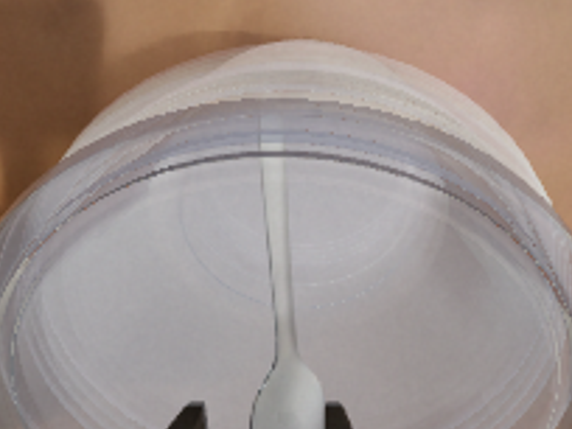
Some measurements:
Question: Under 10 centimetres from the camera, pixel [480, 9]?
Answer: No.

Question: camera to pixel [43, 57] distance pls
Report lengths in centimetres. Reply in plain English.
Answer: 20.0 centimetres, roughly.

Question: If you stretched a string from pixel [121, 74] straight to pixel [480, 9], how long would it be? Report lengths in centimetres. Reply in plain English.
Answer: The distance is about 10.6 centimetres.

Question: What's the camera depth reading for pixel [23, 29]? Report lengths in centimetres. Reply in plain English.
Answer: Pixel [23, 29] sits about 19.6 centimetres away.

Question: Depth estimate for pixel [51, 161], please. Report lengths in centimetres. Reply in plain English.
Answer: Depth: 21.8 centimetres.

Question: Could you estimate how far pixel [564, 29] is from the camera? Report lengths in centimetres. Reply in plain English.
Answer: Somewhere near 18.6 centimetres.

